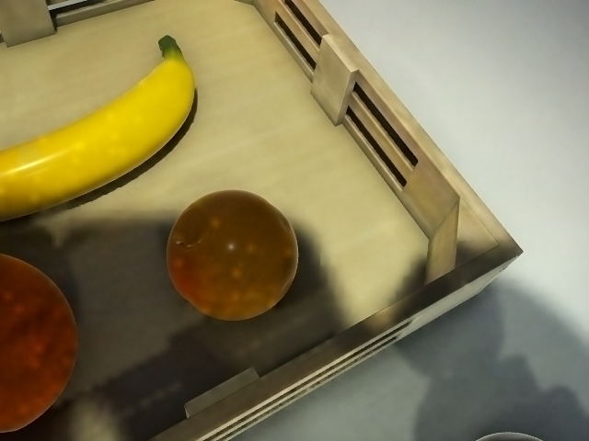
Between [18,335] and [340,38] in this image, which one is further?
[340,38]

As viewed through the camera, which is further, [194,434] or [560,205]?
[560,205]

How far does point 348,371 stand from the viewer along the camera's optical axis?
0.926 feet

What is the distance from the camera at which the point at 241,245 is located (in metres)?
0.239

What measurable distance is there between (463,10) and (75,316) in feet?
1.131

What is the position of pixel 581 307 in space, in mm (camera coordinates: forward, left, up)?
(316, -159, -48)

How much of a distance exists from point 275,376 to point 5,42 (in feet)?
0.873

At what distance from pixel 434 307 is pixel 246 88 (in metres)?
0.181

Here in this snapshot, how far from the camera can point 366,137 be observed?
1.113 ft

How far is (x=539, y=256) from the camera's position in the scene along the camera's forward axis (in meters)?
0.329

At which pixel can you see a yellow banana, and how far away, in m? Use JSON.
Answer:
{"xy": [54, 179], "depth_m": 0.275}

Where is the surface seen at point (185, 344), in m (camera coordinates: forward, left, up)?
(0.273, 0.052, -0.060)

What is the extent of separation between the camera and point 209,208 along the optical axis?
0.248 metres

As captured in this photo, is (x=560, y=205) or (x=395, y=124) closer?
(x=395, y=124)

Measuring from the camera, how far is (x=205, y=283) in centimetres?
24.1

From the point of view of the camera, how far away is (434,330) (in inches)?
11.76

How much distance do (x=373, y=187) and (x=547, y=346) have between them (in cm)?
12.7

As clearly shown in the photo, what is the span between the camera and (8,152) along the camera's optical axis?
27.3cm

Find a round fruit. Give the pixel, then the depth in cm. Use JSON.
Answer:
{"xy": [227, 242], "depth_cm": 23.8}
